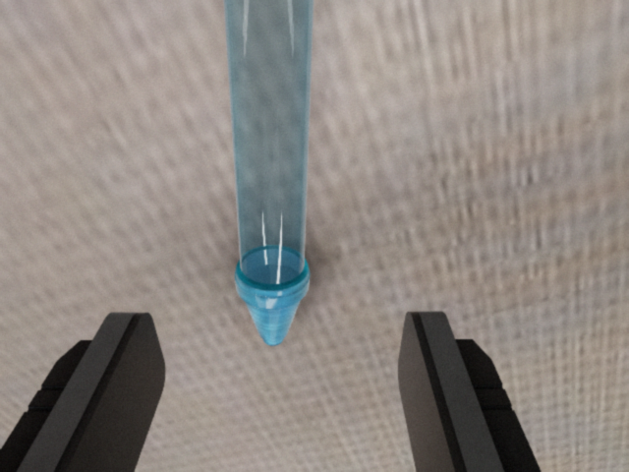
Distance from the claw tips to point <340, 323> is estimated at 0.15 m.
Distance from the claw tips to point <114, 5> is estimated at 0.13 m.
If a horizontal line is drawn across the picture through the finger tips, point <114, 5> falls above it.
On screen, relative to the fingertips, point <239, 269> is higher.
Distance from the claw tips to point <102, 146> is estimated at 0.13 m.
